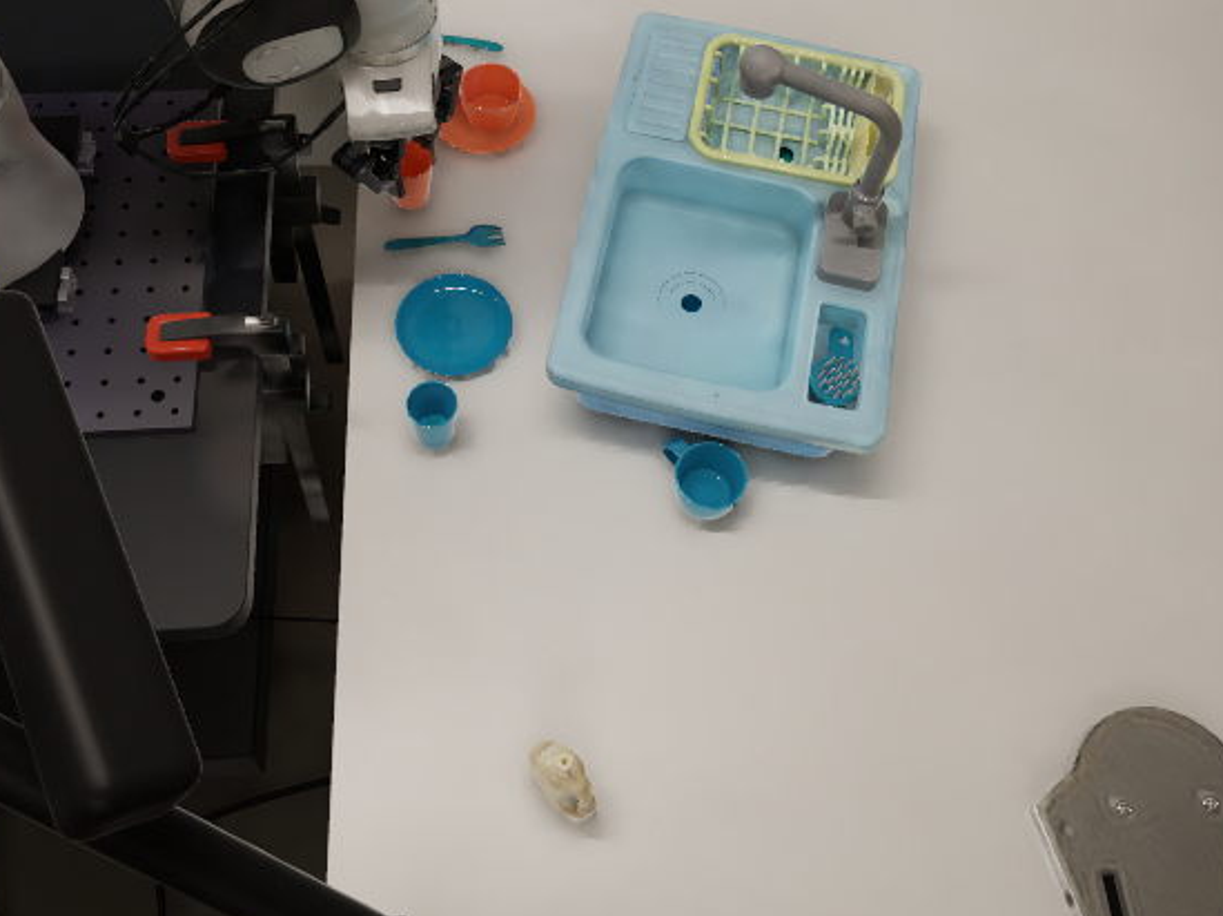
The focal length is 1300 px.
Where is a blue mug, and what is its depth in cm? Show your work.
Location: (705, 478)
Edges: (699, 443), (721, 515)
Apparent size = sqrt((721 - 699)^2 + (515 - 443)^2) = 75 px
True size ≈ 6.2 cm
Depth = focal length * true size / apparent size = 1300 * 6.2 / 75 = 107.5 cm
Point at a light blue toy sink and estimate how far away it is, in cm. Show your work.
Location: (662, 308)
Edges: (586, 196), (904, 264)
Apparent size = sqrt((904 - 586)^2 + (264 - 196)^2) = 325 px
True size ≈ 26.8 cm
Depth = focal length * true size / apparent size = 1300 * 26.8 / 325 = 107.2 cm
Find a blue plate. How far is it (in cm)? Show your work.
Location: (442, 322)
Edges: (394, 325), (512, 325)
Apparent size = 512 - 394 = 118 px
True size ≈ 10.0 cm
Depth = focal length * true size / apparent size = 1300 * 10.0 / 118 = 110.2 cm
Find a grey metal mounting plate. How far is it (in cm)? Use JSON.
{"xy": [1212, 905], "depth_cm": 90.4}
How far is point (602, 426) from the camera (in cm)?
107.7
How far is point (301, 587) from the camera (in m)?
1.65
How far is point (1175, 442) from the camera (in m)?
1.11
